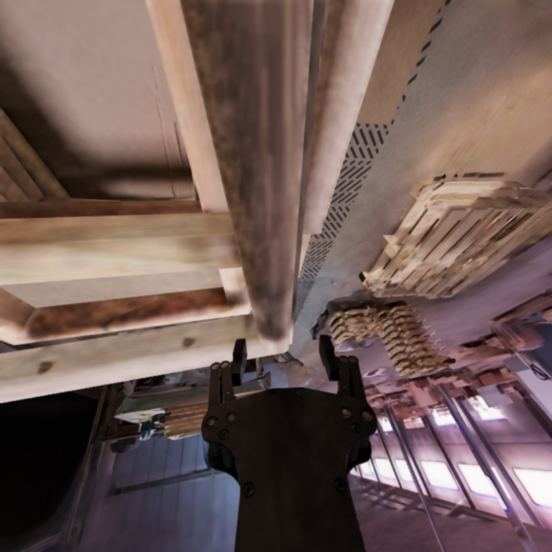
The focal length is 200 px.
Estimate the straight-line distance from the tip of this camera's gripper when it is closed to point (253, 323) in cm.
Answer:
4.6

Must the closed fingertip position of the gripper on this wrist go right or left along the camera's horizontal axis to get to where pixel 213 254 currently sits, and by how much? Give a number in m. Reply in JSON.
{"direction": "left", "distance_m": 0.050}

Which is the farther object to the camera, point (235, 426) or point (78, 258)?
point (78, 258)

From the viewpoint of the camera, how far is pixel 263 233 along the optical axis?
3.31 inches

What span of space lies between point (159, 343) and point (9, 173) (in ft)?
1.147

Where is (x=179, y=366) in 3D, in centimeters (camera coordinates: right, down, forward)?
(-9.0, 8.4, 18.8)

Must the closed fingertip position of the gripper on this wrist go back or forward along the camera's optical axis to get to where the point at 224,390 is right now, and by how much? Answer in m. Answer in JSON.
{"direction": "back", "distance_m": 0.046}

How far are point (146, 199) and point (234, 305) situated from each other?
0.314 m

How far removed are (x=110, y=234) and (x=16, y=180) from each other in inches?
13.10

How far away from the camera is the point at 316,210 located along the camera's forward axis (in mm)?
222

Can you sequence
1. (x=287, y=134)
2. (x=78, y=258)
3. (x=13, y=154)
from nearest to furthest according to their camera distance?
1. (x=287, y=134)
2. (x=78, y=258)
3. (x=13, y=154)

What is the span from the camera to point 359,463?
0.344 ft

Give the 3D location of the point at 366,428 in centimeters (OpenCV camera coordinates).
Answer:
(4.4, 7.5, 9.9)

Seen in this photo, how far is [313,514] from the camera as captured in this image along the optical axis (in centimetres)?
7.3

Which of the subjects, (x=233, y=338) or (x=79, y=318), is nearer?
(x=233, y=338)

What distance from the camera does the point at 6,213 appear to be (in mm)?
189

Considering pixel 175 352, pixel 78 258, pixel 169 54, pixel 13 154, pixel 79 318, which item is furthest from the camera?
pixel 13 154

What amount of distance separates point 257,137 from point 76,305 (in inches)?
13.60

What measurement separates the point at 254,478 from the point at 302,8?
147 mm

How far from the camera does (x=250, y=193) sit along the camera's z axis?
7.1cm

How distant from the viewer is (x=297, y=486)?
0.080 meters

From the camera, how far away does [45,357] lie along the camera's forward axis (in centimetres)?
18.8

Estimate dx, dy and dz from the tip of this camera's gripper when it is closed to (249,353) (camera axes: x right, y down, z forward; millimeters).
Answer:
(-31, 13, 21)

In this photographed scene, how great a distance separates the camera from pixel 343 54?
0.443 feet

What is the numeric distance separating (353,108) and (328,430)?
21.7 cm

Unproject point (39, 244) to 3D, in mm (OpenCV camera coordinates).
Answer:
(-145, -19, 123)

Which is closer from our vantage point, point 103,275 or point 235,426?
point 235,426
